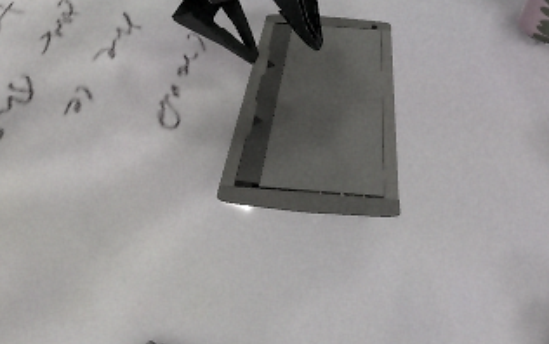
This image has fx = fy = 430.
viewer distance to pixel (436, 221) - 34 centimeters.
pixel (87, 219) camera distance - 37 centimeters.
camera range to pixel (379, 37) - 49 centimeters.
